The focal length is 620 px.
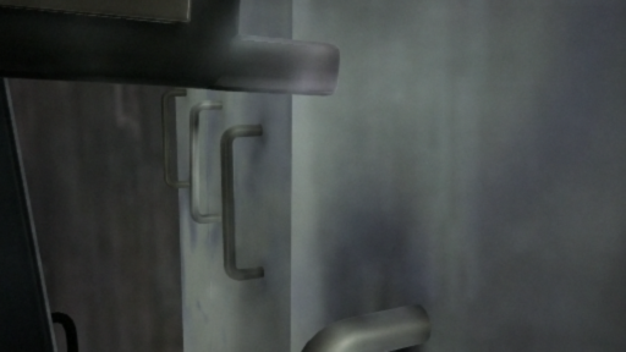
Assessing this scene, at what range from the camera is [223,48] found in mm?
69

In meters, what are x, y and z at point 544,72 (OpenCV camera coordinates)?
(0.035, -0.016, 0.095)

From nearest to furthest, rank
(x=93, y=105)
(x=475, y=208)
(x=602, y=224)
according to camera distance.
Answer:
(x=602, y=224) < (x=475, y=208) < (x=93, y=105)

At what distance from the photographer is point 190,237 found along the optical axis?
27.64 inches

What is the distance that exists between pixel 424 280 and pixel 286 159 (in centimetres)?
25.1

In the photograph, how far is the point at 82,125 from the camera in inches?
31.05

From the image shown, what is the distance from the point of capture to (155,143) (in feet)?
2.729

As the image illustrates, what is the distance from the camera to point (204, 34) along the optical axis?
6.8cm

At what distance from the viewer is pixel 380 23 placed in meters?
0.137

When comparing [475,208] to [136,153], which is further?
[136,153]

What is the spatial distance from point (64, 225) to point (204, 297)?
26.1 cm

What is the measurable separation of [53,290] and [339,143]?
758 mm

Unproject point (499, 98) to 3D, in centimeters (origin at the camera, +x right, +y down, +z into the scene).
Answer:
(3.1, -1.3, 10.4)

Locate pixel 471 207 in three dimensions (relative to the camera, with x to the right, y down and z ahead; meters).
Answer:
(0.029, 0.006, 0.113)

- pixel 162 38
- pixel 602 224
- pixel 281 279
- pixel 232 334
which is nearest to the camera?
pixel 162 38

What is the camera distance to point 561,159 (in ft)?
0.305

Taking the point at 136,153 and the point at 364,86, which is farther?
the point at 136,153

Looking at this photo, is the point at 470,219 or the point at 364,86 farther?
the point at 364,86

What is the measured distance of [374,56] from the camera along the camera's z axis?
14.1 cm

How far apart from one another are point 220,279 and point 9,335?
490mm

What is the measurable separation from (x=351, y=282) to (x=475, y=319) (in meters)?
0.049

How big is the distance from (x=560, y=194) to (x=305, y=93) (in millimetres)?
45

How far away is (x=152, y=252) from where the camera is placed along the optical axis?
2.821 feet
